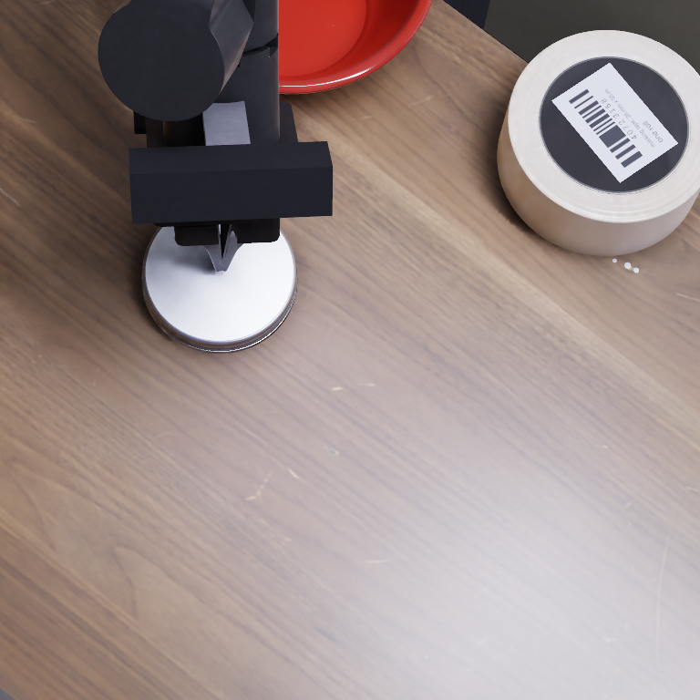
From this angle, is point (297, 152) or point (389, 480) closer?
point (297, 152)

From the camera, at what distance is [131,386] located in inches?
40.83

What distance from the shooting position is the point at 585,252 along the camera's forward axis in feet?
3.52

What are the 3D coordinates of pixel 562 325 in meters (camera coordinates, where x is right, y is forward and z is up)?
(0.117, 1.061, 0.013)

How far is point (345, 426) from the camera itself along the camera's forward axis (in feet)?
3.40

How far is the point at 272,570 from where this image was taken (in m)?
1.01

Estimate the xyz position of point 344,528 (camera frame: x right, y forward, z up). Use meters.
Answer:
(-0.003, 1.017, -0.094)

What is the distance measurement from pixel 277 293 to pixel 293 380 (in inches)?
1.88

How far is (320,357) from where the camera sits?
1.05 metres

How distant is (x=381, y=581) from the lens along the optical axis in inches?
39.70

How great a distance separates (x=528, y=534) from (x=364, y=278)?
0.551 ft

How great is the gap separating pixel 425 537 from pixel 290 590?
7.7 centimetres

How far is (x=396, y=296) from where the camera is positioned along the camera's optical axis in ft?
3.48

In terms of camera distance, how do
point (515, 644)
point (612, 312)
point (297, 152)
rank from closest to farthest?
1. point (297, 152)
2. point (515, 644)
3. point (612, 312)

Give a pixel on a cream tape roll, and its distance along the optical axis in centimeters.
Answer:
(576, 154), 104.2 centimeters

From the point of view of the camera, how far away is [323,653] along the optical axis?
3.263ft

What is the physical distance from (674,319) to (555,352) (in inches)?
2.75

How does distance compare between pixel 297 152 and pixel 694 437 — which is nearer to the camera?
pixel 297 152
